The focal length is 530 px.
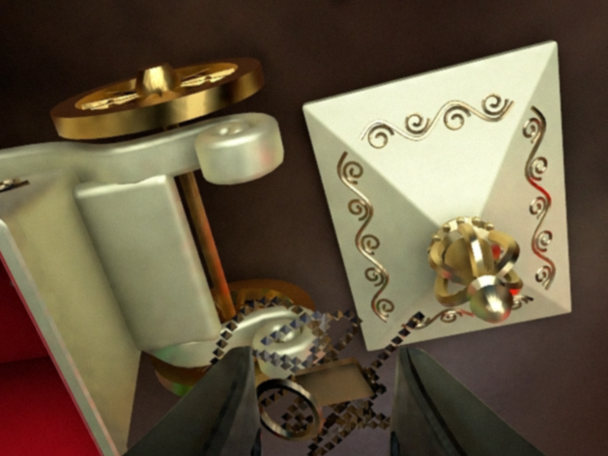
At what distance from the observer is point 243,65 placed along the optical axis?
139mm

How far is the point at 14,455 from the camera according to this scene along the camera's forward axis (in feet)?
0.419

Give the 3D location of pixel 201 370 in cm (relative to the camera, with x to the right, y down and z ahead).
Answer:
(-3.0, 4.2, 15.9)

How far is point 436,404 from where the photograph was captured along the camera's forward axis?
0.062 m

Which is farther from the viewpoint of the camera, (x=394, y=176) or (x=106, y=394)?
(x=394, y=176)

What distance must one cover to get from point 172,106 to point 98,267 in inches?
1.83

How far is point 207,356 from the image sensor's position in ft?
0.488

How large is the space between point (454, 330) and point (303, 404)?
12.8 centimetres

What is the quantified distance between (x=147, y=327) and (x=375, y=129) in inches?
3.42

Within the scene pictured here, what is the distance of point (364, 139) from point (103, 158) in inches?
3.01

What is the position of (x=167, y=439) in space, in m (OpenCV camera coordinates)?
(-0.013, 0.021, 0.052)

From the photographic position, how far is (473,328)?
0.199 m

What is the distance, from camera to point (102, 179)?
0.127m

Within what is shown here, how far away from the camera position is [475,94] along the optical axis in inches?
6.20

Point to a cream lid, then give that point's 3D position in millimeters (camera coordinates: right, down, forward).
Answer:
(461,230), at (43, 1, 147)

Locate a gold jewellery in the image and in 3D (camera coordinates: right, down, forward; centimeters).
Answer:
[321, 378], at (0.2, 2.1, 7.5)

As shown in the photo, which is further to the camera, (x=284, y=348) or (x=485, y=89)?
(x=485, y=89)

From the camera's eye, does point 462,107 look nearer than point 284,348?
No

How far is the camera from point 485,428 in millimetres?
56
